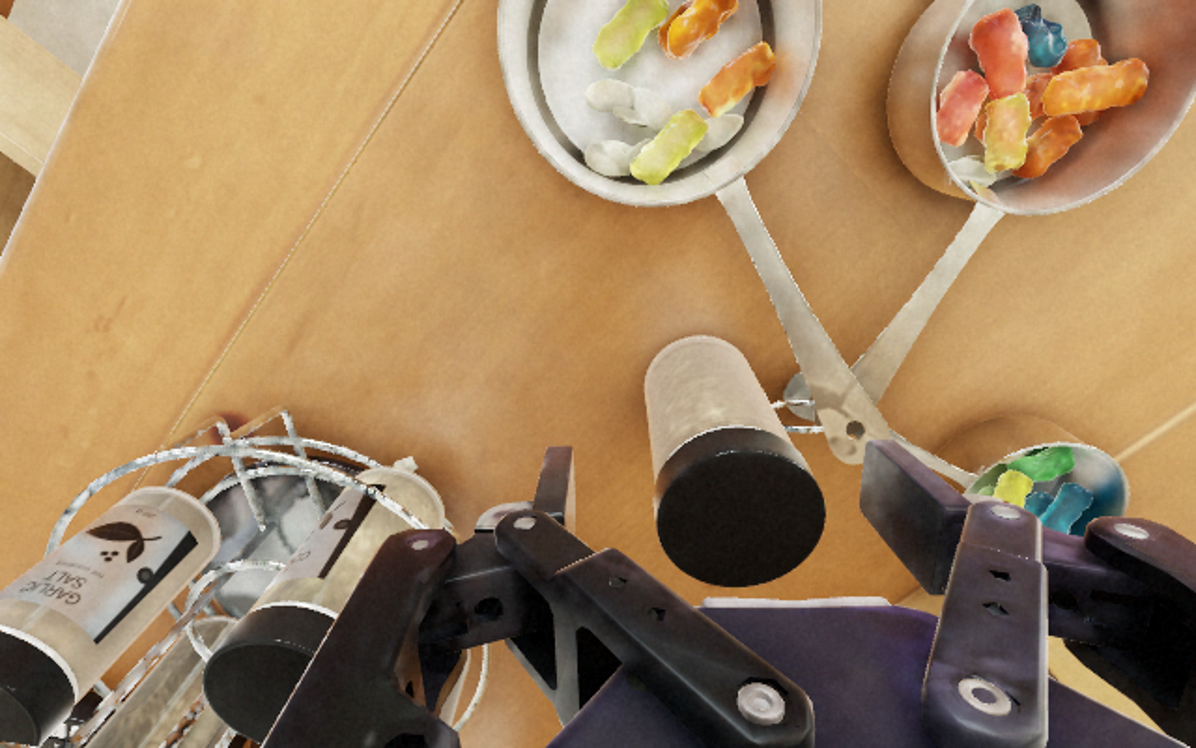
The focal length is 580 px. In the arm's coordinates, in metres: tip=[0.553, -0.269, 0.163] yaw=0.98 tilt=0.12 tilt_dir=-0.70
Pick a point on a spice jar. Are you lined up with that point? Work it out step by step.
Spice jar: pixel (683, 410)
Spot straight below the gripper: (685, 367)
Offset right in the image ≈ -0.008 m
Offset up in the image ≈ 0.009 m, after correcting for the viewing angle (in raw pixels, the point is below the landing spot)
Image right, in the arm's axes = (cos(yaw), sin(yaw)) = (cos(0.98), sin(0.98)) = (0.557, 0.830)
Image up, in the arm's axes = (-sin(yaw), cos(yaw)) = (-0.830, 0.557)
Move = offset right × image right + offset up × image up = -0.008 × (0.557, 0.830) + 0.009 × (-0.830, 0.557) = (-0.012, -0.002) m
Target = tip + move = (0.553, -0.269) + (-0.012, -0.002) = (0.541, -0.271) m
Length of the move = √((-0.012)² + (-0.002)²) = 0.012 m
Lined up (within 0.02 m)? 0.012 < 0.02, so yes
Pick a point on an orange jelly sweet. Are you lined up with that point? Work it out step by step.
Orange jelly sweet: pixel (759, 57)
Spot straight below the gripper: (685, 367)
Offset right in the image ≈ 0.018 m
Offset up in the image ≈ 0.108 m
Image right, in the arm's axes = (cos(yaw), sin(yaw)) = (cos(0.98), sin(0.98)) = (0.557, 0.830)
Image up, in the arm's axes = (-sin(yaw), cos(yaw)) = (-0.830, 0.557)
Move = offset right × image right + offset up × image up = 0.018 × (0.557, 0.830) + 0.108 × (-0.830, 0.557) = (-0.080, 0.075) m
Target = tip + move = (0.553, -0.269) + (-0.080, 0.075) = (0.473, -0.194) m
Length of the move = √((-0.080)² + 0.075²) = 0.110 m
Lined up (within 0.02 m)? 0.110 ≥ 0.02, so no
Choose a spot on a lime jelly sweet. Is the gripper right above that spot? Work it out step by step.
Lime jelly sweet: pixel (630, 28)
Spot straight below the gripper: (685, 367)
Offset right in the image ≈ -0.023 m
Offset up in the image ≈ 0.116 m
Image right, in the arm's axes = (cos(yaw), sin(yaw)) = (cos(0.98), sin(0.98)) = (0.557, 0.830)
Image up, in the arm's axes = (-sin(yaw), cos(yaw)) = (-0.830, 0.557)
Move = offset right × image right + offset up × image up = -0.023 × (0.557, 0.830) + 0.116 × (-0.830, 0.557) = (-0.109, 0.046) m
Target = tip + move = (0.553, -0.269) + (-0.109, 0.046) = (0.444, -0.223) m
Length of the move = √((-0.109)² + 0.046²) = 0.118 m
Lined up (within 0.02 m)? 0.118 ≥ 0.02, so no
